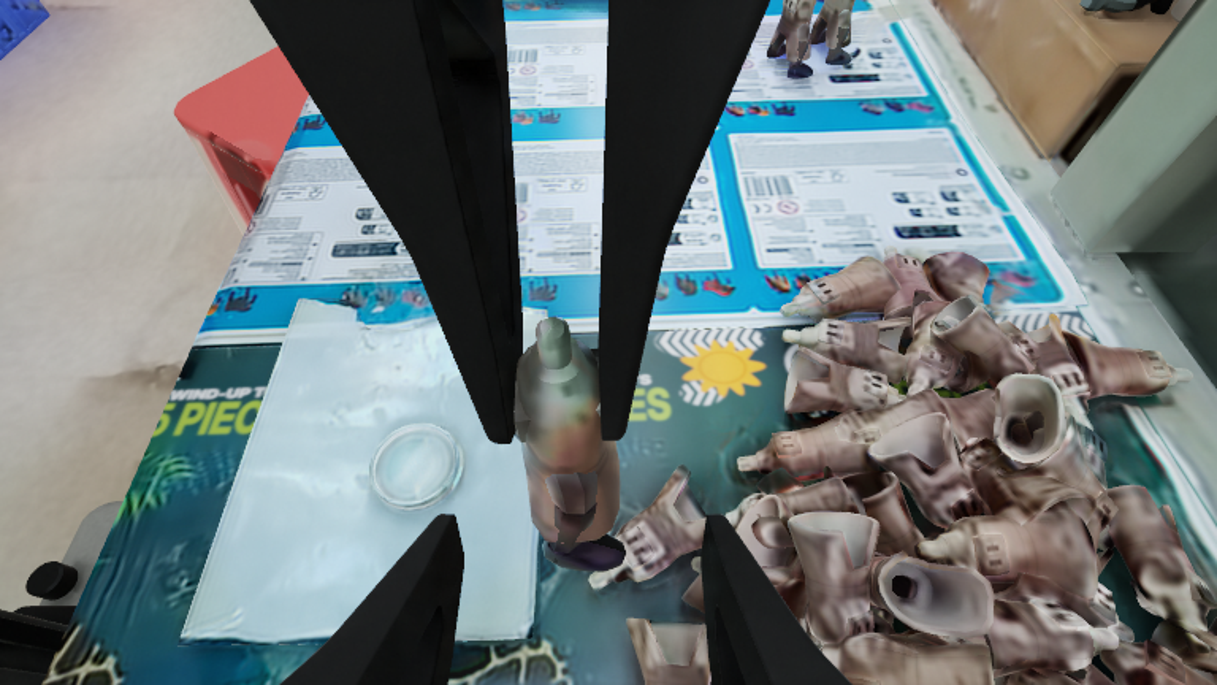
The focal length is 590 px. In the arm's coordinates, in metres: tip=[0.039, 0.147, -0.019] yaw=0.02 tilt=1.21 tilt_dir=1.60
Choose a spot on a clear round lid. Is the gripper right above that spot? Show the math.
Clear round lid: pixel (406, 454)
Where the gripper would land: (584, 549)
Error right in the image ≈ -0.076 m
Error up in the image ≈ 0.064 m
Image right, in the arm's axes = (cos(yaw), sin(yaw)) = (cos(0.02), sin(0.02)) = (1.000, 0.020)
Image up, in the arm's axes = (-sin(yaw), cos(yaw)) = (-0.020, 1.000)
Move = error right × image right + error up × image up = -0.076 × (1.000, 0.020) + 0.064 × (-0.020, 1.000) = (-0.077, 0.062) m
Target = tip + move = (0.039, 0.147) + (-0.077, 0.062) = (-0.038, 0.209) m
Distance to move = √((-0.077)² + 0.062²) = 0.099 m
Lined up (within 0.02 m)? 0.099 ≥ 0.02, so no
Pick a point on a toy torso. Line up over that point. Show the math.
Toy torso: pixel (988, 546)
Where the gripper would land: (584, 549)
Error right in the image ≈ 0.119 m
Error up in the image ≈ 0.019 m
Image right, in the arm's axes = (cos(yaw), sin(yaw)) = (cos(0.02), sin(0.02)) = (1.000, 0.020)
Image up, in the arm's axes = (-sin(yaw), cos(yaw)) = (-0.020, 1.000)
Move = error right × image right + error up × image up = 0.119 × (1.000, 0.020) + 0.019 × (-0.020, 1.000) = (0.119, 0.021) m
Target = tip + move = (0.039, 0.147) + (0.119, 0.021) = (0.158, 0.168) m
Distance to move = √(0.119² + 0.021²) = 0.121 m
Lined up already (within 0.02 m)? 0.121 ≥ 0.02, so no
